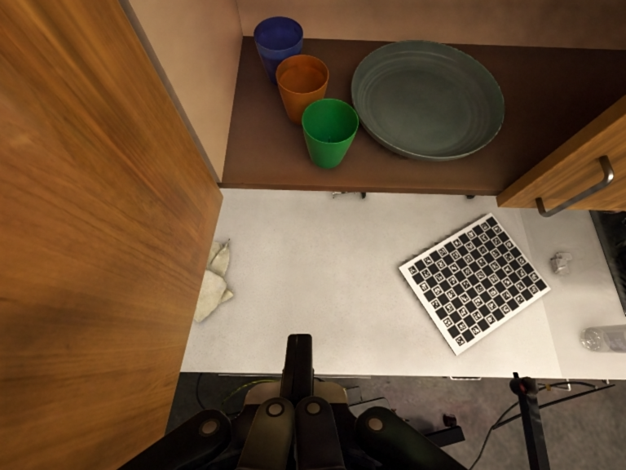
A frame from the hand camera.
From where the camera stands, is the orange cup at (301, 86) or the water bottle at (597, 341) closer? The orange cup.
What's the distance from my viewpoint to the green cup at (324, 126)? 46 centimetres.
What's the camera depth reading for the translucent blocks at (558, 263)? 93 centimetres.
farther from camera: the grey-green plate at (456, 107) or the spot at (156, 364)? The grey-green plate at (456, 107).
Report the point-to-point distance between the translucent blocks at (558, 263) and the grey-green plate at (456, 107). 75 centimetres.
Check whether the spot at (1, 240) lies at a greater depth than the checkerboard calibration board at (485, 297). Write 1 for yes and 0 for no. 0
